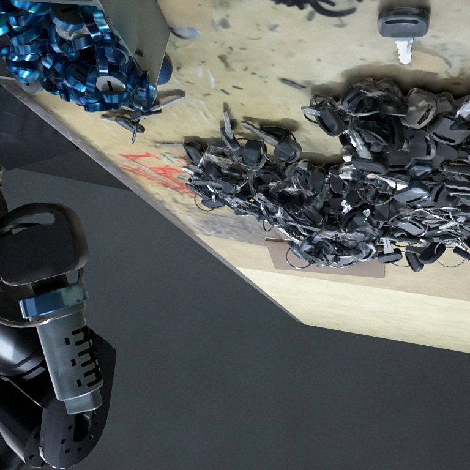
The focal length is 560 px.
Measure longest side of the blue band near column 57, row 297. Probably 1.7 centimetres.
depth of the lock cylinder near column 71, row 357 Estimated at 14.4 centimetres.
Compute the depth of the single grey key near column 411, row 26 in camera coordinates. Its depth is about 28.3 centimetres.
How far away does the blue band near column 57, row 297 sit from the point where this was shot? Roughly 14.1 centimetres.
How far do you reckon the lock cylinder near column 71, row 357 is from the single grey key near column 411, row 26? That's roughly 23.5 centimetres.
